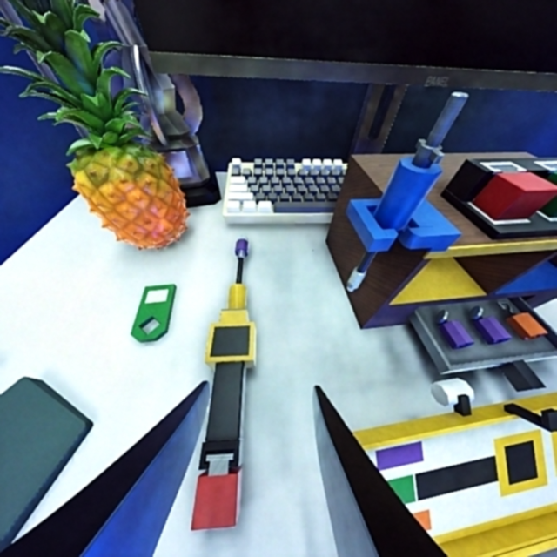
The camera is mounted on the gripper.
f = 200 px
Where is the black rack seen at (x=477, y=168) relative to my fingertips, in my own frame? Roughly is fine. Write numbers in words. Right by fourteen centimetres, up by eleven centimetres, forward by eight centimetres
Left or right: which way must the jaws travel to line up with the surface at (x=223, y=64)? Left
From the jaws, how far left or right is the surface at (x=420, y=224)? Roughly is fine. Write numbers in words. Right by nine centimetres
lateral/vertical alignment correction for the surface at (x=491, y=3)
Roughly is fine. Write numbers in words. Right by twenty centimetres, up by twenty-seven centimetres
